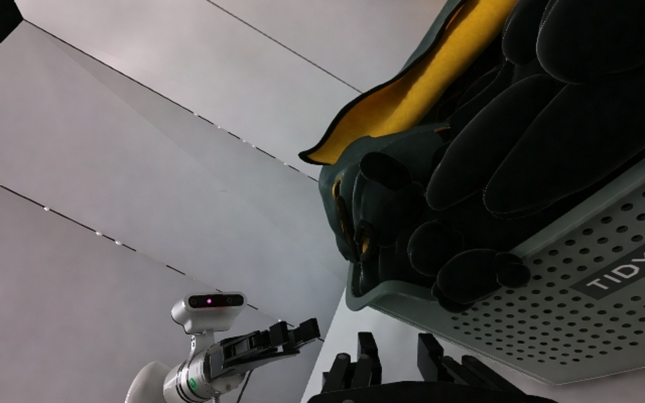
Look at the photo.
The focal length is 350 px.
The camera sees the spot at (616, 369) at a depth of 259 mm.
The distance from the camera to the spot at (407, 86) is 325 mm.
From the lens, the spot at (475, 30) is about 235 mm away.
